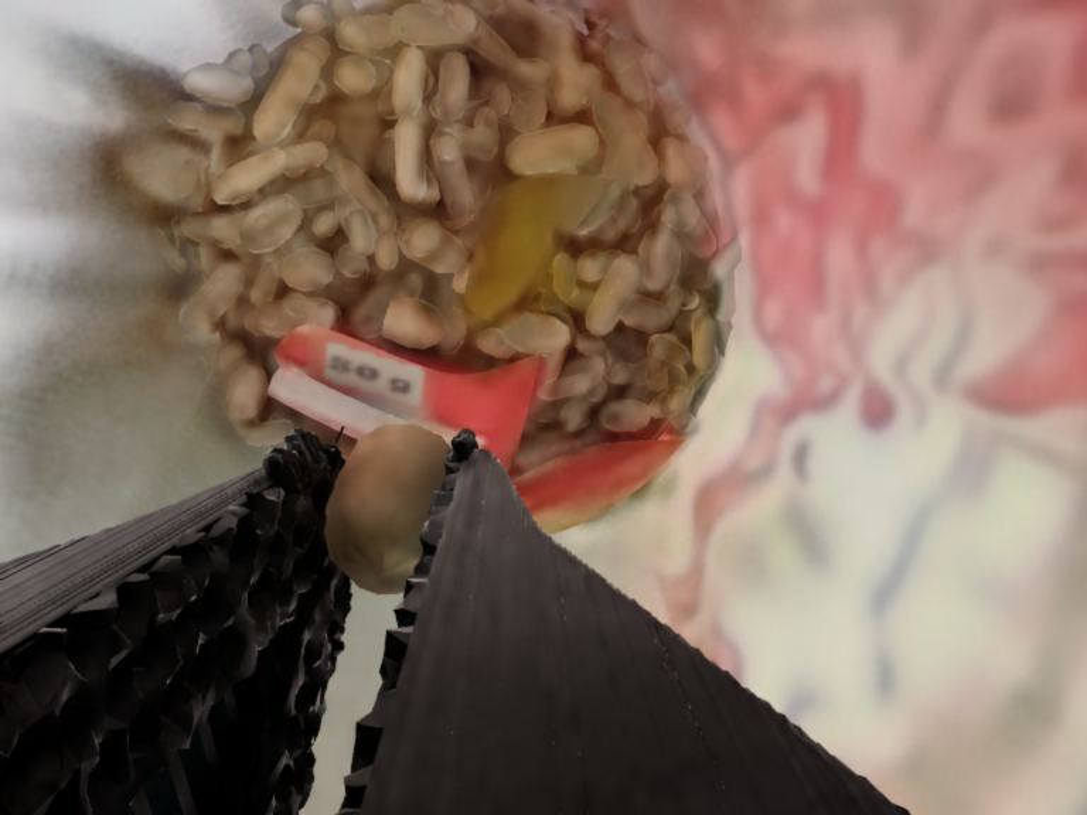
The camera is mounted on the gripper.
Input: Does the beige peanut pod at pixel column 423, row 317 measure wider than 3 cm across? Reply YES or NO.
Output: NO
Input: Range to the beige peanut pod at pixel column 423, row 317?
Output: About 25.4 cm.
